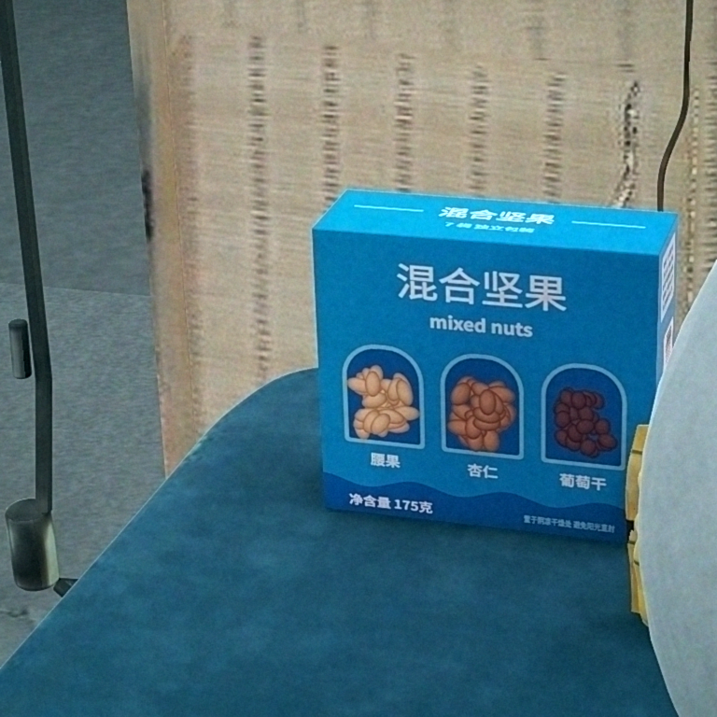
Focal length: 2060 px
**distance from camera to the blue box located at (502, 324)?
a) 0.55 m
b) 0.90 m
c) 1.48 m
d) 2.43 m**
b

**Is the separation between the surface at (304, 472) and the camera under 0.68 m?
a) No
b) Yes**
a

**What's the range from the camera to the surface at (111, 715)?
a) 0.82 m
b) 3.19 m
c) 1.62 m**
a

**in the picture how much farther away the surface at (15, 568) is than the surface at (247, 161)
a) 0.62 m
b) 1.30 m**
a

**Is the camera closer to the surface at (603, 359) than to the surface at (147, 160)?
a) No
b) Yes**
b

